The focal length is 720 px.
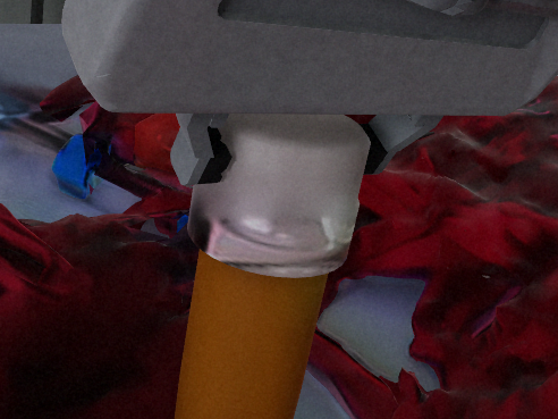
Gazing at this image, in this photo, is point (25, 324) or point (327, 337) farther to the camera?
point (327, 337)

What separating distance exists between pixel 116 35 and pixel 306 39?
6.0cm

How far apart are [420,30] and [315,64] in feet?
0.137

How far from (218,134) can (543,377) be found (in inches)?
12.62

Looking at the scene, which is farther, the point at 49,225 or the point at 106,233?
the point at 106,233

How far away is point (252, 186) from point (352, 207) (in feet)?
0.152

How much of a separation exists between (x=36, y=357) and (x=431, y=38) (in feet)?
0.761

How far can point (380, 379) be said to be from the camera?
18.45 inches

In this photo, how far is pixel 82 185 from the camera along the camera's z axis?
0.661m

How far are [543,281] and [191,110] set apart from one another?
0.481 metres

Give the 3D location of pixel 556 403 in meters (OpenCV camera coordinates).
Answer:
(0.155, 0.108, 0.393)

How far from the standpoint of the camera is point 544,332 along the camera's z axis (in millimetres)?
507

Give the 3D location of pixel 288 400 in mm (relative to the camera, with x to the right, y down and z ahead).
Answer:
(5, 87, 329)

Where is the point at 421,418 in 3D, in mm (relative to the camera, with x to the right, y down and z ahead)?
(82, 121, 411)

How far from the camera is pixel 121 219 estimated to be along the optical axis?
540mm

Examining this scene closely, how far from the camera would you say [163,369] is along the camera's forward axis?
42.4cm

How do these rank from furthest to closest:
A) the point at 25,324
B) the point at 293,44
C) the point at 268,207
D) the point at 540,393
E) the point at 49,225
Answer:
1. the point at 49,225
2. the point at 540,393
3. the point at 25,324
4. the point at 268,207
5. the point at 293,44

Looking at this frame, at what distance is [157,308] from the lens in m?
0.481

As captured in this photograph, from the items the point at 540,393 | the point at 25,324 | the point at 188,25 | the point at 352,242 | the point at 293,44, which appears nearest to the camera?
the point at 188,25

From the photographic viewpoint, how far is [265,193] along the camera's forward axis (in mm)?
274

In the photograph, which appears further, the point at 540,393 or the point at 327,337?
the point at 327,337

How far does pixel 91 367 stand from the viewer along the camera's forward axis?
1.281ft

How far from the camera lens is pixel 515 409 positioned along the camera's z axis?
0.399m
